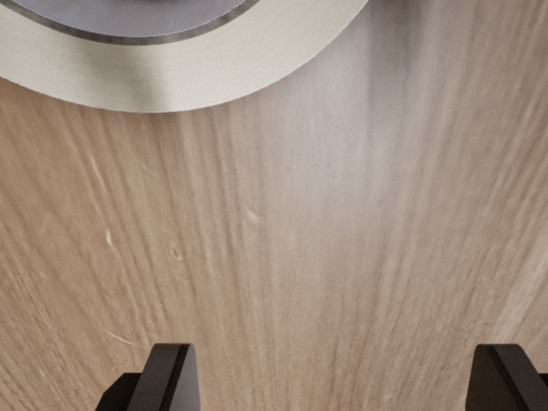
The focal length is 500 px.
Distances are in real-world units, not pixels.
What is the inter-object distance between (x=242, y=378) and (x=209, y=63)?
0.178m

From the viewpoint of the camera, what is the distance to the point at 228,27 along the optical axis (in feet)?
0.348

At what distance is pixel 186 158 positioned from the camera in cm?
15.9

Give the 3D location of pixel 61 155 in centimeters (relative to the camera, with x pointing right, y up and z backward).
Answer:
(-6.5, 1.5, -15.8)

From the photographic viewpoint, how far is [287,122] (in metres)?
0.150

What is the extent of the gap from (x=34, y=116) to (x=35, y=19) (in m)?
0.050

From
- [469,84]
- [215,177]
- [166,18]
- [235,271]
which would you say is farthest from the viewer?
[235,271]

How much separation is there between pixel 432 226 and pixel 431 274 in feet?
0.089

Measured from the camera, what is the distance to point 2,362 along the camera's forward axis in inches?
9.34

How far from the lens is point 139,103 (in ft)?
0.389

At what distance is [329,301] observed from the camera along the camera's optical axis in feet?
0.680

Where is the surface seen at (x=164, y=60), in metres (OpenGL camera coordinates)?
(-0.024, 0.032, -0.111)

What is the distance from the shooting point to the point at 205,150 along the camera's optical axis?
0.514ft

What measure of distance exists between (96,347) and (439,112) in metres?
0.177

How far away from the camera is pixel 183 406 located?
0.089 m

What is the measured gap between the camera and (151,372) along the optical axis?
0.286ft

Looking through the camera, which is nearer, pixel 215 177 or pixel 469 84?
pixel 469 84

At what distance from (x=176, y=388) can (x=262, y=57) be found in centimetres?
6.9

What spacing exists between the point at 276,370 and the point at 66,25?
18.5 centimetres

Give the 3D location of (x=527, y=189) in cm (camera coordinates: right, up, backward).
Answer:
(8.6, 0.6, -16.6)

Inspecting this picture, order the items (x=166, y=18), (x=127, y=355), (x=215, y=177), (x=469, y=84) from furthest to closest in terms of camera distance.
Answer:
(x=127, y=355) > (x=215, y=177) > (x=469, y=84) > (x=166, y=18)

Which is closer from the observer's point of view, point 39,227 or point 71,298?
point 39,227
